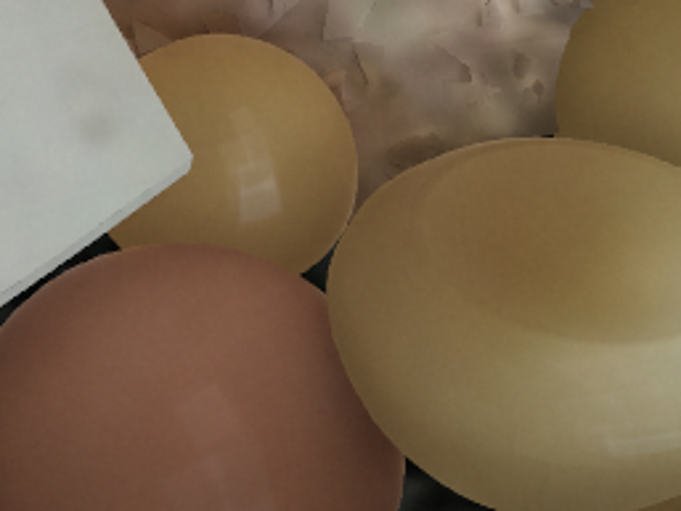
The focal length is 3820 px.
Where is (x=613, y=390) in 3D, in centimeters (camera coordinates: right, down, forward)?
(2.6, 1.3, 36.5)

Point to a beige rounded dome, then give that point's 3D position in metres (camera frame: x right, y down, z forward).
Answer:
[581,366], at (0.023, 0.011, 0.365)

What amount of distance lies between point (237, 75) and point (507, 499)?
0.054 m

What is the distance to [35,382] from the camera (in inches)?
14.76

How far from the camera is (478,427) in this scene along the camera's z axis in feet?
1.201

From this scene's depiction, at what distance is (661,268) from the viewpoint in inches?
14.98

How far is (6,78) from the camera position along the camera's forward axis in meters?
0.364

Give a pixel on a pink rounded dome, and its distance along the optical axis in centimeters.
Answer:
(208,379), 37.2 centimeters

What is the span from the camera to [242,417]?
0.371m

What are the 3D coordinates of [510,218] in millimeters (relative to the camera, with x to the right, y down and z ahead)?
(17, -4, 384)

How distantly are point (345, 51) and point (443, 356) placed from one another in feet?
0.167

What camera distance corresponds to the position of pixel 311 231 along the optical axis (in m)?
0.395

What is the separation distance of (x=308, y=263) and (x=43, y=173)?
45 mm

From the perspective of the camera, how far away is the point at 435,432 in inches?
14.53

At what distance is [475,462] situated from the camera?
1.210 ft
